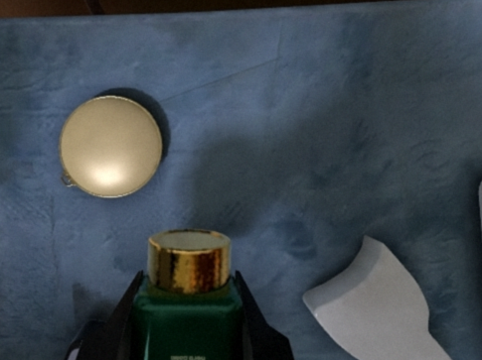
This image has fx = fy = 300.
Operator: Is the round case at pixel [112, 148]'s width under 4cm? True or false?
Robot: false
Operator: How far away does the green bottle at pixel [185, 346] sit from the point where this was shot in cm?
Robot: 9.7
